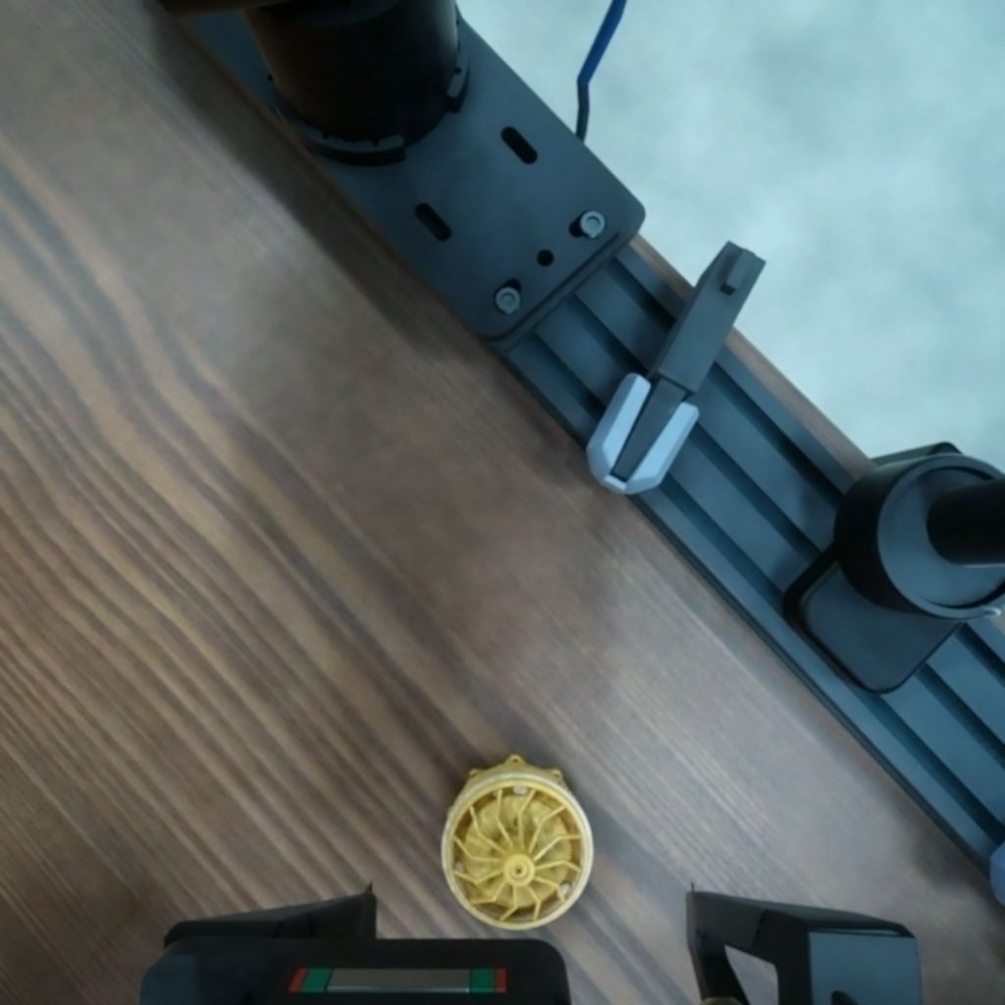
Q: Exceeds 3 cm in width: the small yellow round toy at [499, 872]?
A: Yep.
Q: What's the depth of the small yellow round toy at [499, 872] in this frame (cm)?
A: Roughly 21.8 cm from the viewpoint.
